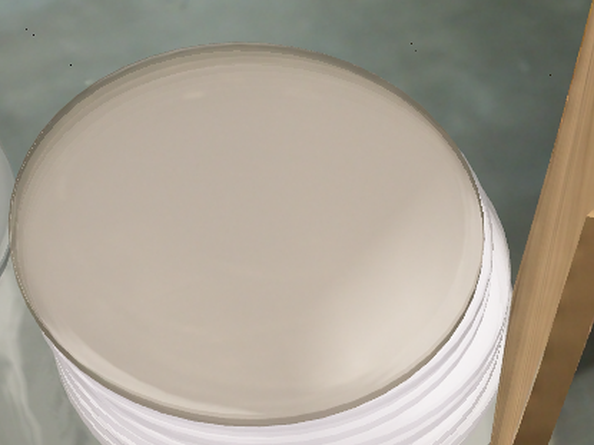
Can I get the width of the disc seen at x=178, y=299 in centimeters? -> approx. 8.4 centimetres
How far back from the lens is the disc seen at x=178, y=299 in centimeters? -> approx. 40.8 centimetres
